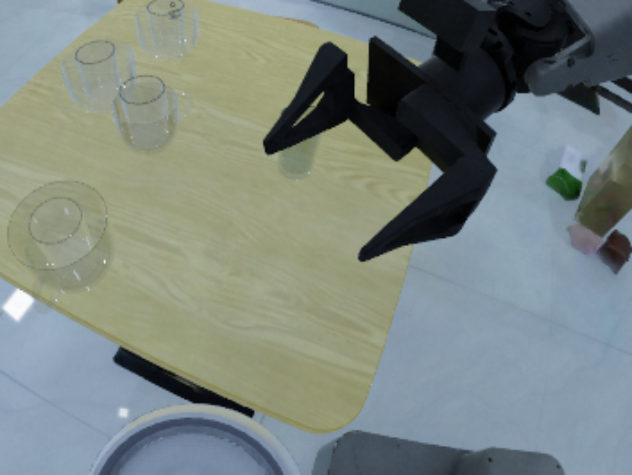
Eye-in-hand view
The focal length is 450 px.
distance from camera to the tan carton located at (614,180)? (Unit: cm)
The camera is 144.9 cm from the tan carton located at (614,180).
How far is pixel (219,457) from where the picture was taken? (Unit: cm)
That's 11.1 cm.
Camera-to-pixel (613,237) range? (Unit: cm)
160.9 cm from the camera.
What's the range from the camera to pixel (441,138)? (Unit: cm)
Roughly 24.9 cm.
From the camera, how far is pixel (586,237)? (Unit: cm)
161.8 cm, roughly.
